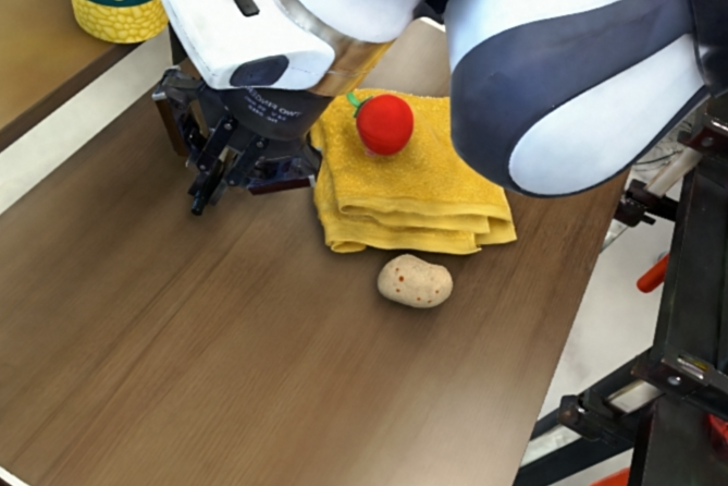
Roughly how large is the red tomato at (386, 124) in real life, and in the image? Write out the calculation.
Actual size ≈ 5.1 cm
Edge pixels: (377, 95), (395, 153)
Size in the image = √((395 − 377)² + (153 − 95)²) = 61 px
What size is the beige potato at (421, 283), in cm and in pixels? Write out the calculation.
Actual size ≈ 5.9 cm
Edge pixels: (382, 270), (450, 293)
Size in the image = √((450 − 382)² + (293 − 270)²) = 72 px
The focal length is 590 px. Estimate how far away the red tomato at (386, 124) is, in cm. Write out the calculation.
Distance = focal length × actual size / size in the image = 590 × 5.1 / 61 = 49.3 cm
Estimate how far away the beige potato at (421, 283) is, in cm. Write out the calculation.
Distance = focal length × actual size / size in the image = 590 × 5.9 / 72 = 48.3 cm
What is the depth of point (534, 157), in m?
0.26
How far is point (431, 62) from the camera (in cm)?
65.8
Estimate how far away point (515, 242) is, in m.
0.55
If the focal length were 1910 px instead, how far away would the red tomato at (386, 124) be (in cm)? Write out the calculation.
Distance = focal length × actual size / size in the image = 1910 × 5.1 / 61 = 159.7 cm
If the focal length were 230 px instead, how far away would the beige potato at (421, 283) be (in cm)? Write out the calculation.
Distance = focal length × actual size / size in the image = 230 × 5.9 / 72 = 18.8 cm
